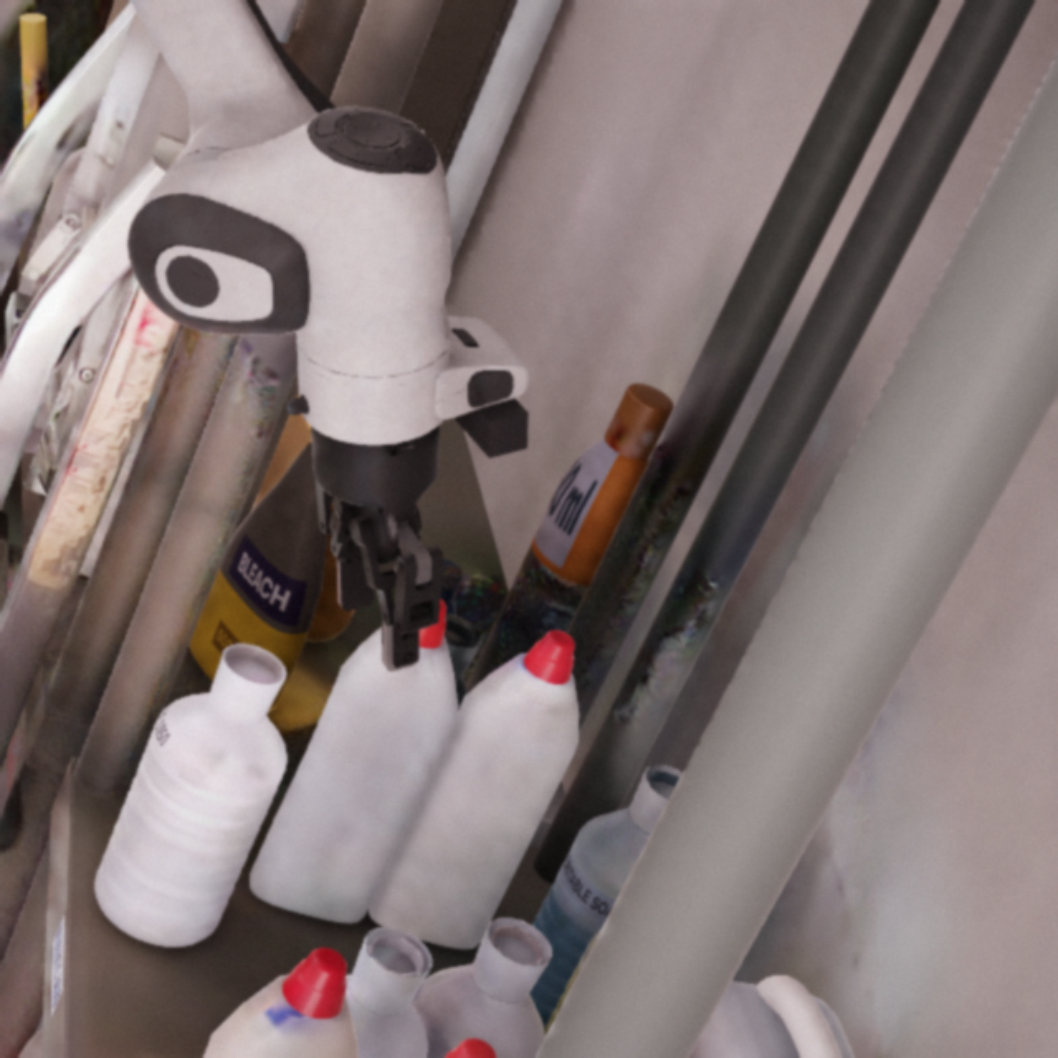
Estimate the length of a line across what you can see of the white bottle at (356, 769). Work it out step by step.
True span ≈ 8.6 cm
Edge pixels: (307, 748), (419, 798)
Span in pixels = √((419 − 307)² + (798 − 748)²) = 123 px
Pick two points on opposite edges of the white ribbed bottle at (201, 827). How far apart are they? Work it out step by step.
True span ≈ 9.0 cm
Edge pixels: (127, 796), (251, 849)
Span in pixels = √((251 − 127)² + (849 − 796)²) = 135 px
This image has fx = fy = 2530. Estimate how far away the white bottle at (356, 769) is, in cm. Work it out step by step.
Distance = focal length × true span ÷ span in pixels = 2530 × 8.6 ÷ 123 = 176.9 cm
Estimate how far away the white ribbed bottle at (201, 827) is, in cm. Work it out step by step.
Distance = focal length × true span ÷ span in pixels = 2530 × 9.0 ÷ 135 = 168.7 cm
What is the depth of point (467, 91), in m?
3.415
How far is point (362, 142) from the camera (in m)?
1.362
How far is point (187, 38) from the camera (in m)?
1.448
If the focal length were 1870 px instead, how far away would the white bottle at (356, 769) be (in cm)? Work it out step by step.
Distance = focal length × true span ÷ span in pixels = 1870 × 8.6 ÷ 123 = 130.7 cm
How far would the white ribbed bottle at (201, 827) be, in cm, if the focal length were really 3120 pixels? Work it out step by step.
Distance = focal length × true span ÷ span in pixels = 3120 × 9.0 ÷ 135 = 208.0 cm
